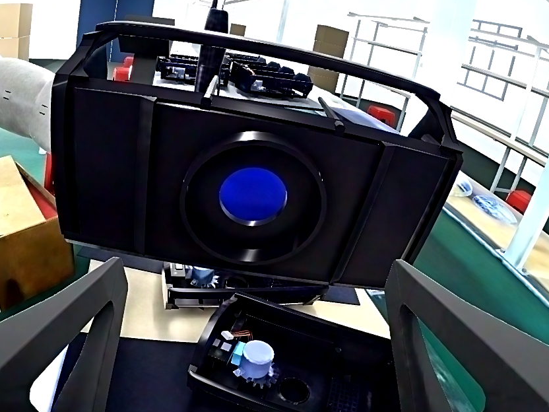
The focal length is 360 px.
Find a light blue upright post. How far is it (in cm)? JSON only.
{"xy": [443, 41], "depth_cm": 36.5}
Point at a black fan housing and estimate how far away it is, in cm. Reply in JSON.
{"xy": [119, 198], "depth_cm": 15.5}
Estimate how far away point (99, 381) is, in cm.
9.3
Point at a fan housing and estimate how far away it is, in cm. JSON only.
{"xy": [245, 84], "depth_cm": 88.3}
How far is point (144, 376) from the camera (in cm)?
30.9
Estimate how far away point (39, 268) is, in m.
1.237
